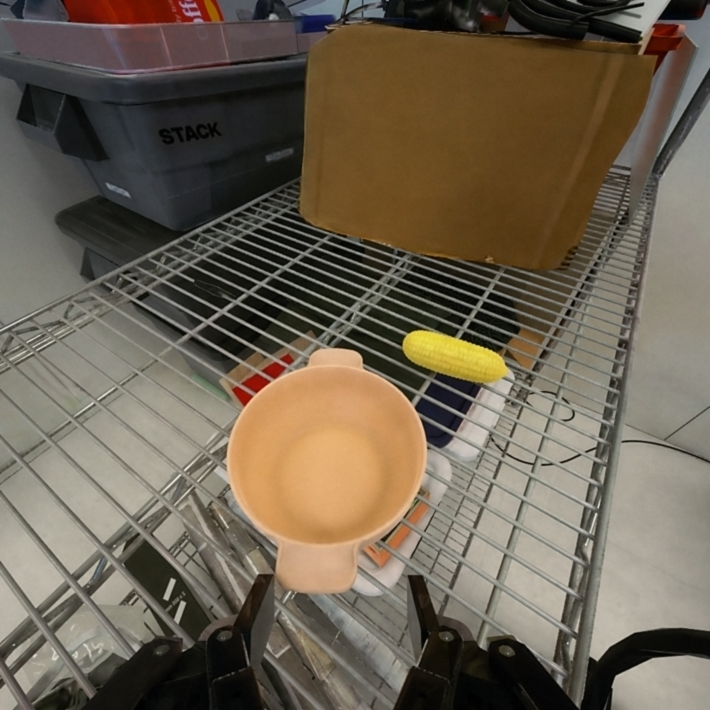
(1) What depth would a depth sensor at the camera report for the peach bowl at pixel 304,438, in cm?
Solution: ~26.4 cm
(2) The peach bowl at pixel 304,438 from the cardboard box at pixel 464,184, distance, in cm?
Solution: ~33.5 cm
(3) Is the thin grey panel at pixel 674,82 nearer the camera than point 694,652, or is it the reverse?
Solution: point 694,652
